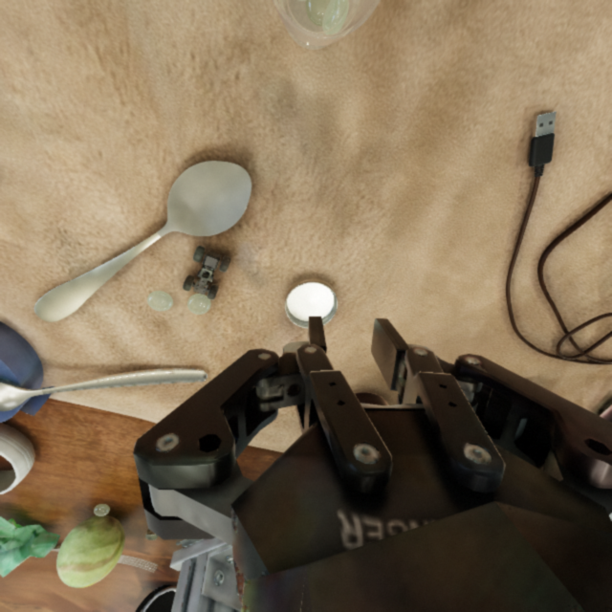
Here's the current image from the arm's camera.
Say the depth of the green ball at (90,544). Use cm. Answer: Estimated at 33.5 centimeters.
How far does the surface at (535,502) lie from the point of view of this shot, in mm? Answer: Maybe 67 millimeters.
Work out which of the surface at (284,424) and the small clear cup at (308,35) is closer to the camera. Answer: The closer one is the small clear cup at (308,35).
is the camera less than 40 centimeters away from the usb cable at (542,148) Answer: yes
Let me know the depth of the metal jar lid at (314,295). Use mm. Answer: Depth: 251 millimeters.
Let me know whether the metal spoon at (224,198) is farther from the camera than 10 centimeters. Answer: yes
